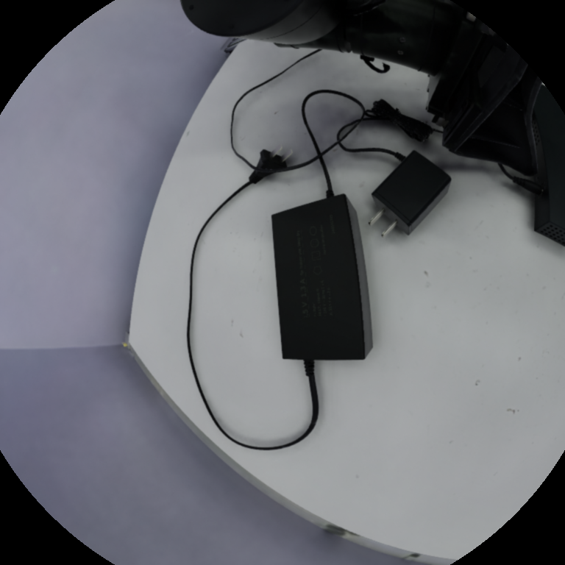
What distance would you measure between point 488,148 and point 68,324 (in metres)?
0.630

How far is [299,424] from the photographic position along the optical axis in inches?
7.06

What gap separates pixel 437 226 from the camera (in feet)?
0.440

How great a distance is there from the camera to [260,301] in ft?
0.685

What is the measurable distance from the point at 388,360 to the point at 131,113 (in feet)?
1.751

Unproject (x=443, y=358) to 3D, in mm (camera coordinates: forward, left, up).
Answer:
(126, -114, -54)

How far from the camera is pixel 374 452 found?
14.2 centimetres

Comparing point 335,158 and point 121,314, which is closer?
point 335,158

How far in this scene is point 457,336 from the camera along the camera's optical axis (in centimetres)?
12.2

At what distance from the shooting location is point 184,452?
237 millimetres

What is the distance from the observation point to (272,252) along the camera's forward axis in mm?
205

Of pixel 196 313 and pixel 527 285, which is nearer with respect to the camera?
pixel 527 285

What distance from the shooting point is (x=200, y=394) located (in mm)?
249

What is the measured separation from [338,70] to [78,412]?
1.894 feet

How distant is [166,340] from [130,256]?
223 millimetres

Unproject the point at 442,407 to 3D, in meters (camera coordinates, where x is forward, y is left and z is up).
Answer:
(0.120, -0.119, -0.093)

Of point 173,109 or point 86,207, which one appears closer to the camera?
point 86,207
